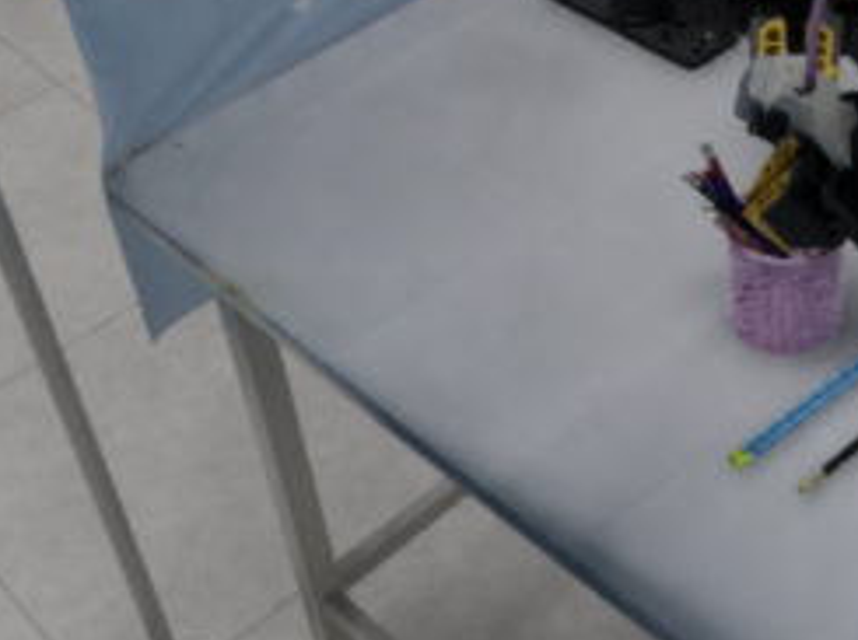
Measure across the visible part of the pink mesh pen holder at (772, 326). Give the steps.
Physical size ≈ 7.8 cm
Opposite edges: (729, 294), (840, 300)
Size in pixels = √((840 - 729)² + (300 - 294)²) = 111 px
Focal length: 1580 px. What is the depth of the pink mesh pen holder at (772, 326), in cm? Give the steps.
Distance = focal length · physical size / size in pixels = 1580 · 7.8 / 111 = 111.0 cm
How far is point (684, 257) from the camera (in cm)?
122.0
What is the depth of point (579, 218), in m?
1.263
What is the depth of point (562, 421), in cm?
109.8
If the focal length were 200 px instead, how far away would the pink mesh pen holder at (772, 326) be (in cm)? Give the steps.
Distance = focal length · physical size / size in pixels = 200 · 7.8 / 111 = 14.1 cm
